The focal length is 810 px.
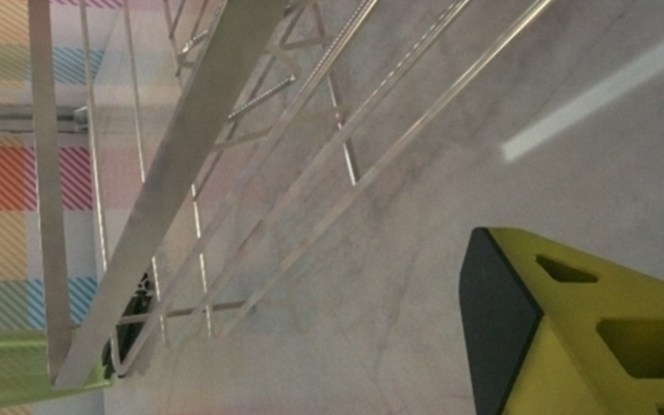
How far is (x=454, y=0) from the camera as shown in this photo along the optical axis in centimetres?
18.9

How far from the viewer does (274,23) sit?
16.7 cm

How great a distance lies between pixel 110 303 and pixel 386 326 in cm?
11.0

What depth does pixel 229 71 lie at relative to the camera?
0.18 meters

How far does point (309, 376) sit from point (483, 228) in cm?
30.7

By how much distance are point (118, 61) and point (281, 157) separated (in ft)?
1.43

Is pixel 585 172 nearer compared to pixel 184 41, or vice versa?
pixel 585 172

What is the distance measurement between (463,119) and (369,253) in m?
0.08

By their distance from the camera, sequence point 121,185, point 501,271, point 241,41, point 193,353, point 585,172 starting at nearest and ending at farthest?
point 501,271, point 241,41, point 585,172, point 193,353, point 121,185

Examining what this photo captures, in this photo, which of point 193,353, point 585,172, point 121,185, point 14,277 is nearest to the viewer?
point 585,172

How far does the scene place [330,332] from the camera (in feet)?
1.23

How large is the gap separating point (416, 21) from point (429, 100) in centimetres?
3.1

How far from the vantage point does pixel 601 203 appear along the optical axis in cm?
22.7

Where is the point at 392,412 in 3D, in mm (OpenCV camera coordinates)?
(23, 81, 327)

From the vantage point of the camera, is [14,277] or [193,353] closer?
[193,353]

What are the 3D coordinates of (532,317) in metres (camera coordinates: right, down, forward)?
(0.020, 0.011, 0.086)

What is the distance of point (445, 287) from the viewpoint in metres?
0.29

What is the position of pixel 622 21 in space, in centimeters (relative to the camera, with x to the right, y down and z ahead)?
(7.6, -4.9, 21.8)

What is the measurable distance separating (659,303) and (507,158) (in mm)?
177

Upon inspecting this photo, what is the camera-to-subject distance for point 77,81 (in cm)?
93.8

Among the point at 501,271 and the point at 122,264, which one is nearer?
the point at 501,271

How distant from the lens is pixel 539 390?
8.7 cm

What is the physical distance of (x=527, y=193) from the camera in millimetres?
253
